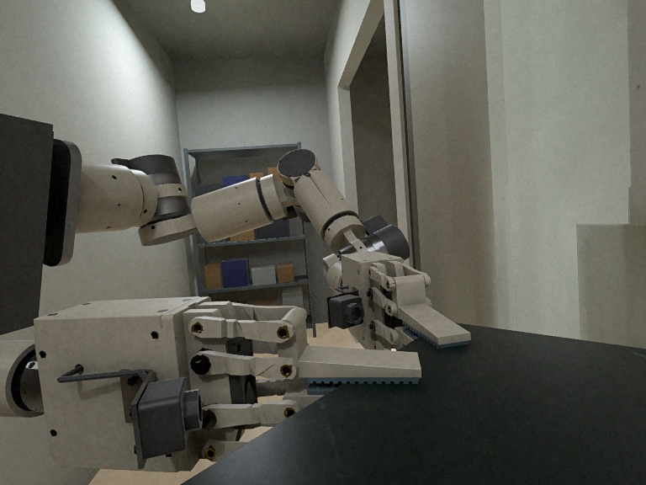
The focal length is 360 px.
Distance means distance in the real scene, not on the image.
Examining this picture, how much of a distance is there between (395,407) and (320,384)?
0.150ft

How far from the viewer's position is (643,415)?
131 mm

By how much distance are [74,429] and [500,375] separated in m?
0.218

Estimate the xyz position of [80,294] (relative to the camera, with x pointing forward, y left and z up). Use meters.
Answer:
(1.674, 1.126, -0.240)

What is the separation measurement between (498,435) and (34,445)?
1.759 m

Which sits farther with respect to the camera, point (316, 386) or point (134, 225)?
point (134, 225)

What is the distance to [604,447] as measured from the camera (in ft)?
0.381

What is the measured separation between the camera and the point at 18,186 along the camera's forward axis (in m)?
0.423

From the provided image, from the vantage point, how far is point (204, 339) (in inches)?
7.19

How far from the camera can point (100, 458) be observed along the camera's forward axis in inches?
7.42

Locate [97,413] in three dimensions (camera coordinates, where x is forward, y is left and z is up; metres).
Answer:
(0.187, 0.117, -0.089)

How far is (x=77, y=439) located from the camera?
190mm

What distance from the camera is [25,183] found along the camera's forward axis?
42.9cm

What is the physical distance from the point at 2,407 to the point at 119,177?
18.85 inches

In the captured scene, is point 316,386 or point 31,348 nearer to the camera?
point 316,386

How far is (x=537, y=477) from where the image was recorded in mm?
107

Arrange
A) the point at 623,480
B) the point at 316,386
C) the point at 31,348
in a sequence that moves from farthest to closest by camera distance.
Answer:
1. the point at 31,348
2. the point at 316,386
3. the point at 623,480

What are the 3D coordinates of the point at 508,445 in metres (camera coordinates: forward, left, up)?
(0.121, -0.062, -0.068)

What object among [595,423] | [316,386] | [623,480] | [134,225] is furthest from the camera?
[134,225]

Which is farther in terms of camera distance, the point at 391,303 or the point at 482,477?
the point at 391,303

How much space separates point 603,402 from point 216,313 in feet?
0.561

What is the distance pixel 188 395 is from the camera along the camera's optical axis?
0.160 m

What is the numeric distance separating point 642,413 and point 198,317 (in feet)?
0.614
